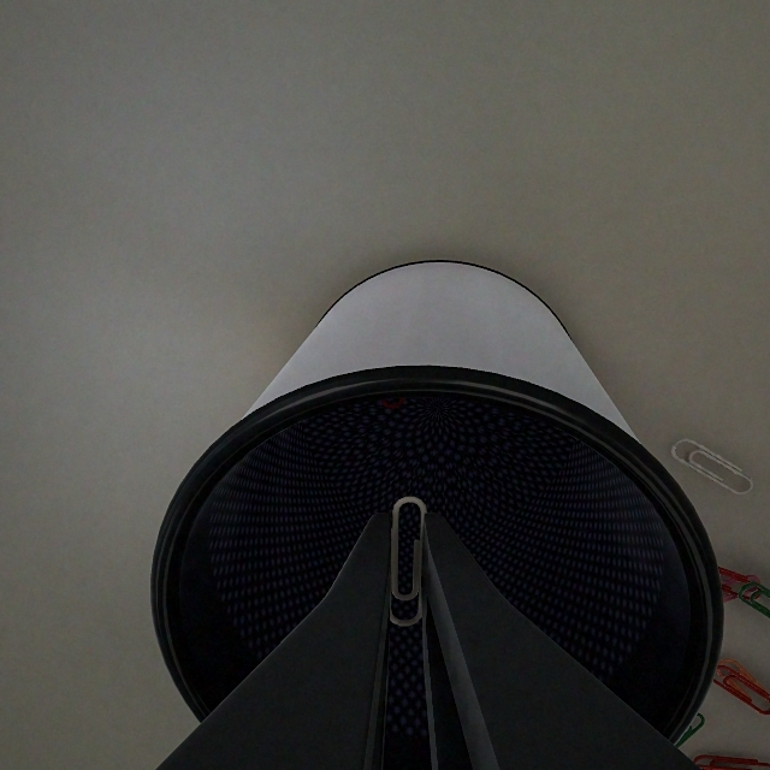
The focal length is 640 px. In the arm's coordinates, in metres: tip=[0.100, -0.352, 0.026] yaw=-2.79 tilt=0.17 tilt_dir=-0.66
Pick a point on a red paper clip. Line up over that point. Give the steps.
Red paper clip: at (758, 689)
Going straight down, the gripper lands at: (421, 402)
Error right in the picture: about 0.112 m
Error up in the picture: about -0.093 m
Picture right, in the arm's axes = (cos(yaw), sin(yaw)) = (cos(-2.79), sin(-2.79)) = (-0.939, -0.344)
Picture up, in the arm's axes = (-sin(yaw), cos(yaw)) = (0.344, -0.939)
Move = error right * picture right + error up * picture up = 0.112 * (-0.939, -0.344) + (-0.093) * (0.344, -0.939) = (-0.137, 0.049) m
New position = tip + move = (0.100, -0.352) + (-0.137, 0.049) = (-0.037, -0.303) m
Length of the move = sqrt((-0.137)^2 + 0.049^2) = 0.145 m
Lined up already (within 0.02 m)? 0.145 >= 0.02, so no
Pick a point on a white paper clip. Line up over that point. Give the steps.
White paper clip: at (738, 472)
Going straight down, the gripper lands at: (421, 402)
Error right in the picture: about 0.092 m
Error up in the picture: about -0.018 m
Picture right, in the arm's axes = (cos(yaw), sin(yaw)) = (cos(-2.79), sin(-2.79)) = (-0.939, -0.344)
Picture up, in the arm's axes = (-sin(yaw), cos(yaw)) = (0.344, -0.939)
Move = error right * picture right + error up * picture up = 0.092 * (-0.939, -0.344) + (-0.018) * (0.344, -0.939) = (-0.093, -0.015) m
New position = tip + move = (0.100, -0.352) + (-0.093, -0.015) = (0.007, -0.367) m
Length of the move = sqrt((-0.093)^2 + (-0.015)^2) = 0.094 m
Lined up already (within 0.02 m)? 0.094 >= 0.02, so no
